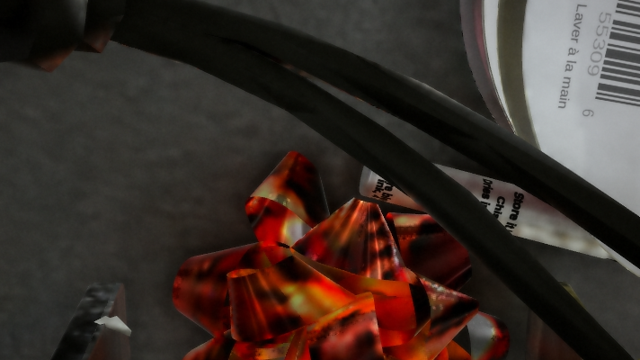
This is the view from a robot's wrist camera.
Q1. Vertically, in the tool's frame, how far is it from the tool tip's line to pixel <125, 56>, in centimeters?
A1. Looks like 5.4 centimetres up.

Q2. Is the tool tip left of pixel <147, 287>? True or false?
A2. false

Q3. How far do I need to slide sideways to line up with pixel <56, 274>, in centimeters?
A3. Best guess: 6.4 centimetres left.

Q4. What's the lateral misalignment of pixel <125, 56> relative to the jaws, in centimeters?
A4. Around 4.5 centimetres left.

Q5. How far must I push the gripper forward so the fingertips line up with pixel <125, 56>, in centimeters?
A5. 1.1 centimetres forward.

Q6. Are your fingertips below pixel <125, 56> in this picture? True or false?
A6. True.

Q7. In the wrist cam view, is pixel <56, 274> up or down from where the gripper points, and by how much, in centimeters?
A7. Offset is 0.2 centimetres up.

